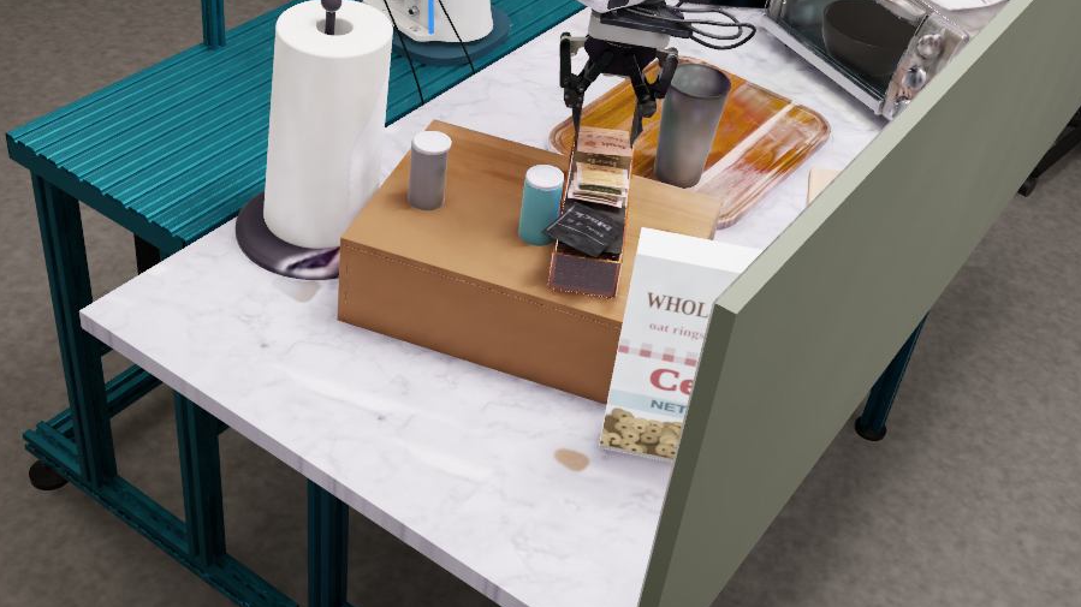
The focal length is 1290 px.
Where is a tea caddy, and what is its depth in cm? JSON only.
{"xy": [571, 278], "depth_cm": 145.0}
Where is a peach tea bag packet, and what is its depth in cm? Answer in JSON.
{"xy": [611, 144], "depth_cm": 155.6}
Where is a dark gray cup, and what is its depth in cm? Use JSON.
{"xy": [690, 136], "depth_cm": 178.0}
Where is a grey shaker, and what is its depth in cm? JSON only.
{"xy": [431, 170], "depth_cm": 151.6}
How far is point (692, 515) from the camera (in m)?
1.111
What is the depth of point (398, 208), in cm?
155.0
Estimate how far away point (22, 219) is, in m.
3.007
